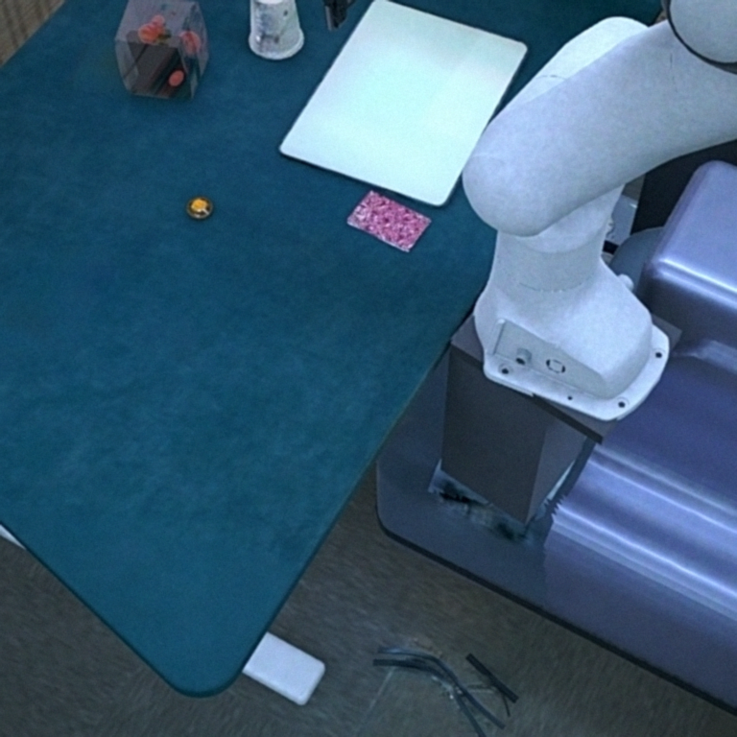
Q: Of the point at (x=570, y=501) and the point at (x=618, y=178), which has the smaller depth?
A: Should be the point at (x=618, y=178).
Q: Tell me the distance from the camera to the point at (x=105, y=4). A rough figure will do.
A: Its depth is about 1.8 m.
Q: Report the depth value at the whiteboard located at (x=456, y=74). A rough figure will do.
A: It's roughly 1.7 m from the lens.
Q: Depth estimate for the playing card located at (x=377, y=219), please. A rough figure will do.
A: Roughly 1.6 m.
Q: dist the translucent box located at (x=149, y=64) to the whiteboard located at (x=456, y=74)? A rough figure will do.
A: My estimate is 0.4 m.
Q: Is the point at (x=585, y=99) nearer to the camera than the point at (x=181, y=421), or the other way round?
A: The closer one is the point at (x=585, y=99).
